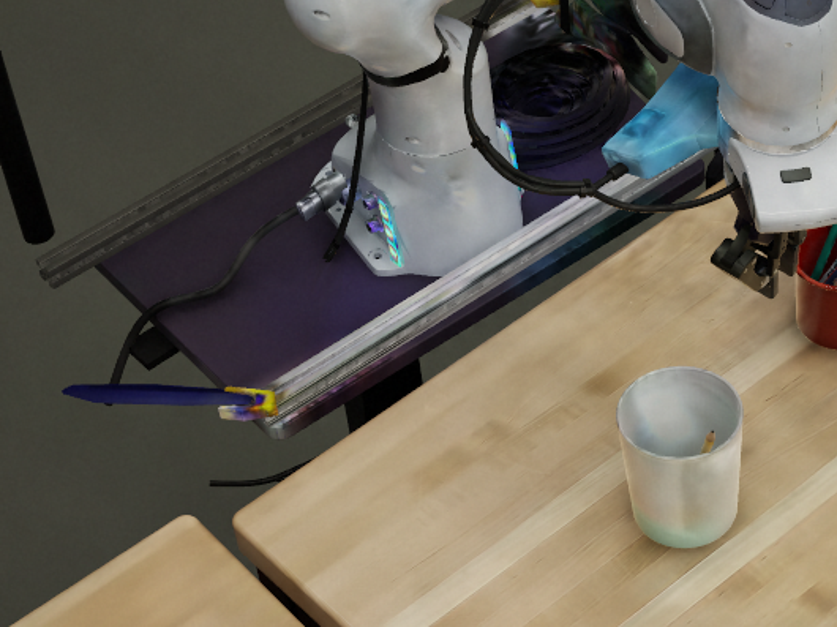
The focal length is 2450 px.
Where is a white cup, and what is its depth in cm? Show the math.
Pixel: (660, 465)
Opposite edges: (679, 366), (679, 547)
Span in pixels = 547 - 366 = 181 px
Physical span ≈ 14.4 cm
Depth = focal length · physical span / span in pixels = 2450 · 14.4 / 181 = 194.9 cm
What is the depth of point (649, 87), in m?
2.511
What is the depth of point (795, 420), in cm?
203.3
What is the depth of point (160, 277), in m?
2.354
